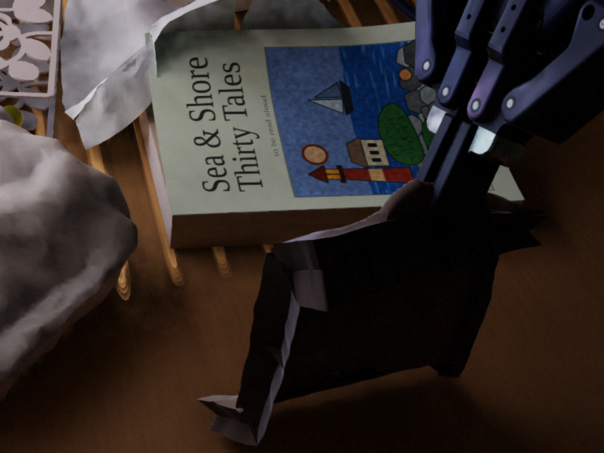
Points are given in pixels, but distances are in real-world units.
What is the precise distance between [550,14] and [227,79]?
0.314m

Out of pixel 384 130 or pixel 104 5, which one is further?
pixel 104 5

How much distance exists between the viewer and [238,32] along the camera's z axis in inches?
32.81

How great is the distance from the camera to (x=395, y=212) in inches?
22.17

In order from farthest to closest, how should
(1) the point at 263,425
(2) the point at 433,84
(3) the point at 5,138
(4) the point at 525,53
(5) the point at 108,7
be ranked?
(5) the point at 108,7, (3) the point at 5,138, (1) the point at 263,425, (2) the point at 433,84, (4) the point at 525,53

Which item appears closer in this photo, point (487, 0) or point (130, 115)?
point (487, 0)

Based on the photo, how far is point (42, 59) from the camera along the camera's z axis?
0.843 meters

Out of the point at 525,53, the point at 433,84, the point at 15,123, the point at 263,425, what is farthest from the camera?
the point at 15,123

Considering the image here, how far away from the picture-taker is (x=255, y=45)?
0.833 m

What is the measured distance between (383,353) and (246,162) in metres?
0.168

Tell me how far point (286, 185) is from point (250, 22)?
112mm

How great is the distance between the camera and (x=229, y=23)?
0.837m

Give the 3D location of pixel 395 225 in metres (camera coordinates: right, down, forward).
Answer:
(0.037, 0.000, 0.573)

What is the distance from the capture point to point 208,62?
824 mm

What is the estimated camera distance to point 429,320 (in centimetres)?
66.7

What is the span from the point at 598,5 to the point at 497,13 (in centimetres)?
5.6

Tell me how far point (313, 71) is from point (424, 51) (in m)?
0.251

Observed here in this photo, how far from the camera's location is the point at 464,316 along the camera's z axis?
0.668 meters

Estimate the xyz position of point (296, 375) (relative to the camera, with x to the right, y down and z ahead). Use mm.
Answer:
(-2, 66, 647)

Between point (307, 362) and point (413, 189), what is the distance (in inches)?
4.70

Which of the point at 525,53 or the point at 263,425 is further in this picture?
the point at 263,425

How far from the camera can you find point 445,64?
1.914 ft

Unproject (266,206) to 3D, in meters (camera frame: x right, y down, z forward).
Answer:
(-0.019, -0.011, 0.772)
